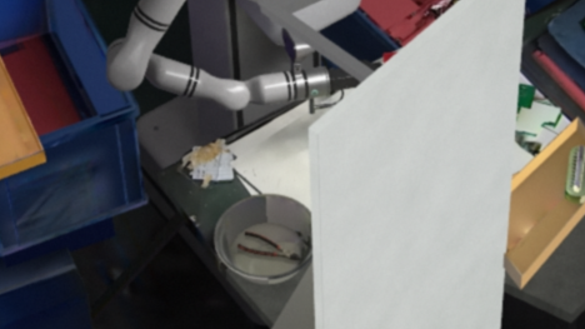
The range from the camera to the point at (224, 159) is 4.64 m.
The grey metal pot located at (254, 268) is at a depth of 4.48 m.
In this image, the depth of the paper scraps located at (198, 163) is roughly 4.63 m.
The segment joining the paper scraps located at (198, 163) and the grey metal pot located at (254, 268) has a length of 0.27 m.
The distance of the point at (44, 115) from the point at (274, 55) is about 0.54 m.
The point at (534, 135) appears at a camera distance of 4.66 m.
